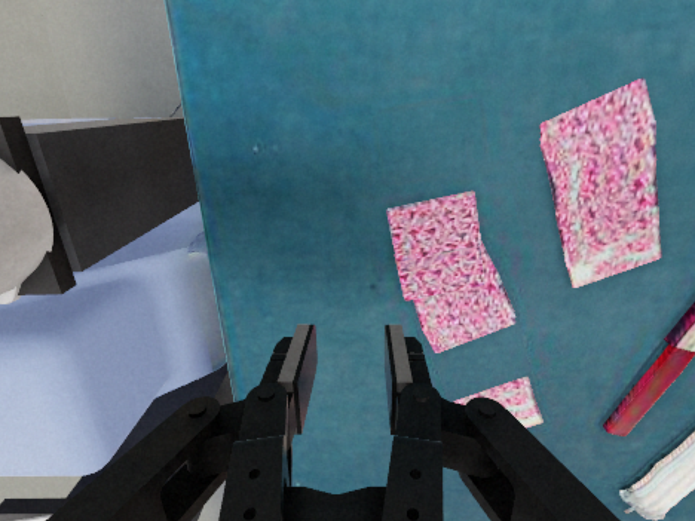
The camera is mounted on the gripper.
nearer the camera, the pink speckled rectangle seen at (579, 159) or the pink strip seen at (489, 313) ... the pink speckled rectangle
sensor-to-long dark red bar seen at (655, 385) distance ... 42.0 cm
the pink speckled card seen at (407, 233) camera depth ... 37.5 cm
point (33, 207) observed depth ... 36.3 cm
